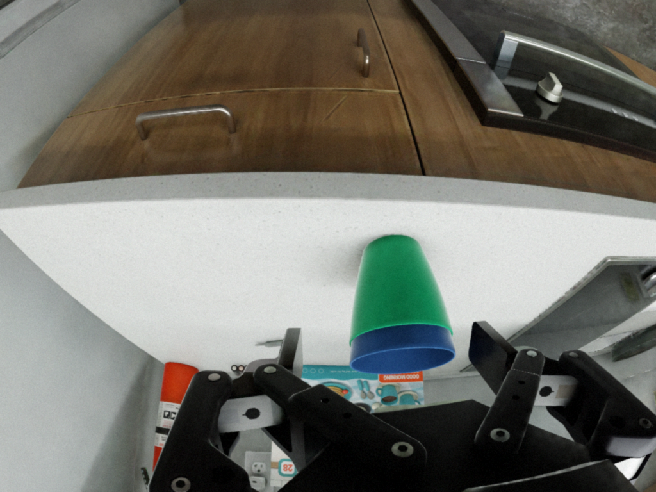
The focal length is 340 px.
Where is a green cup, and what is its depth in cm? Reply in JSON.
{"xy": [407, 284], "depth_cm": 22.5}
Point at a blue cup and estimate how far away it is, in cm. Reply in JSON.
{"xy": [375, 346], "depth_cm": 20.6}
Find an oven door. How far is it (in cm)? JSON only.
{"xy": [494, 23], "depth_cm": 50.7}
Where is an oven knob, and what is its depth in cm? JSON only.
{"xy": [546, 88], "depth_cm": 32.9}
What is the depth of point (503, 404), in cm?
7.6
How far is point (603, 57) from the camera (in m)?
0.521
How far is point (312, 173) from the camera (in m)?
0.246
